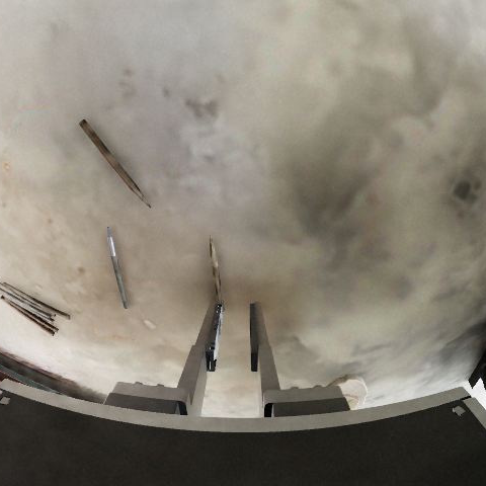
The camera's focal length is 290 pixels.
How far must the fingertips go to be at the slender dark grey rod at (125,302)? That's about 90 mm.
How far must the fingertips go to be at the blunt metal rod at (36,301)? That's about 184 mm.
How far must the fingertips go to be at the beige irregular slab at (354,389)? That's about 216 mm.
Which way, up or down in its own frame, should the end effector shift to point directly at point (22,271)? It's up.
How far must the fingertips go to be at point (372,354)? That's about 177 mm.
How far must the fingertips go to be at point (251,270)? That's about 30 mm.
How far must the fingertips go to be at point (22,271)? That's about 185 mm.
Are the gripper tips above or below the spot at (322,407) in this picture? In the picture, the gripper tips are above the spot at (322,407).
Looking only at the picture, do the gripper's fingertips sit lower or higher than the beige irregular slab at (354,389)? In the picture, the gripper's fingertips appear higher than the beige irregular slab at (354,389).
